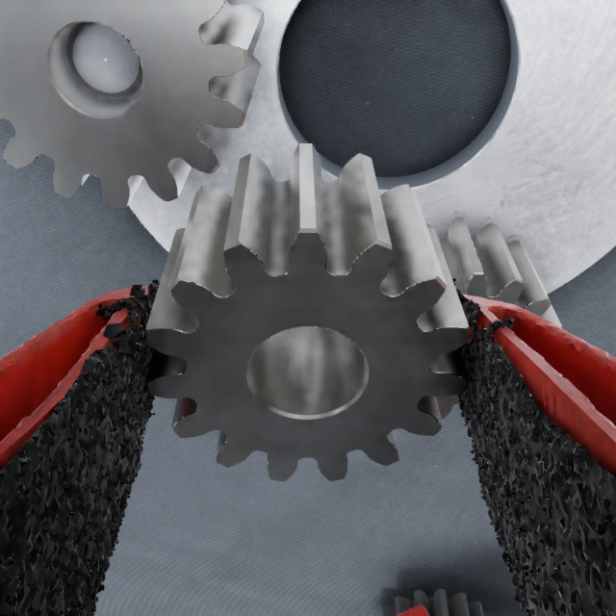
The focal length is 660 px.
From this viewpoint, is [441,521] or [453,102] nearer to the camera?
[453,102]

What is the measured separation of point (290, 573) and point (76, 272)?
0.479 feet

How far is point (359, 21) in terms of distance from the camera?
0.141m

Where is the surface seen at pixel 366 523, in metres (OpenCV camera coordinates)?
(0.021, 0.077, 0.236)

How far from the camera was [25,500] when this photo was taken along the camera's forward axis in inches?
1.92

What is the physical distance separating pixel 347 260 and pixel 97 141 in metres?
0.060

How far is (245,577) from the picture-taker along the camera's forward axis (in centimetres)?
25.7

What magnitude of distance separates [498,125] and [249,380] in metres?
0.093

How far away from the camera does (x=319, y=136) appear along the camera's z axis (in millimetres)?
156

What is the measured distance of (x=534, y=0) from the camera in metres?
0.130

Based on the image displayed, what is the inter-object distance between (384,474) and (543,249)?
9.7 cm

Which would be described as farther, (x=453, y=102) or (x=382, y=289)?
(x=453, y=102)

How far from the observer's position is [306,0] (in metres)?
0.139

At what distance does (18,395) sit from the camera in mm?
70

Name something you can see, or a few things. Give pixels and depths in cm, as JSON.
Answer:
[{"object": "gear", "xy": [365, 304], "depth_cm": 7.8}]

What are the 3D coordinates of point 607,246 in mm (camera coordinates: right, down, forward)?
(73, -15, 161)

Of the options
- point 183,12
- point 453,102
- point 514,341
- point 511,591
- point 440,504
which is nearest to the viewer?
point 514,341

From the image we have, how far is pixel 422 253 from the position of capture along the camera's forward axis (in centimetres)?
8.1
